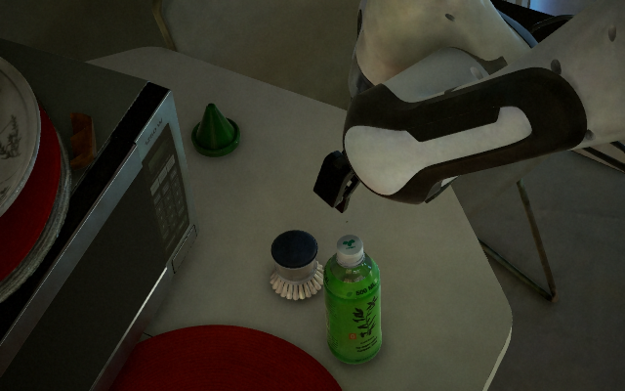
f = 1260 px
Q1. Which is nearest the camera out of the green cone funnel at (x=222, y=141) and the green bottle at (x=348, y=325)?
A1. The green bottle

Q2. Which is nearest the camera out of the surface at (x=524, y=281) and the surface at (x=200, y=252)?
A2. The surface at (x=200, y=252)

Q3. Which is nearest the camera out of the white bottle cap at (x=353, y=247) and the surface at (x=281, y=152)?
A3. The white bottle cap at (x=353, y=247)

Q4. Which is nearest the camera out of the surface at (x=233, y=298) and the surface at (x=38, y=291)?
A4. The surface at (x=38, y=291)

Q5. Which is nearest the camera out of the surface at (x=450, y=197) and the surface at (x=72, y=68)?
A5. The surface at (x=72, y=68)

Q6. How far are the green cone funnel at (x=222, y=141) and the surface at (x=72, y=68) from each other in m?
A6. ~0.34 m

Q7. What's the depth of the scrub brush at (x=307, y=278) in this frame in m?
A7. ~1.58 m

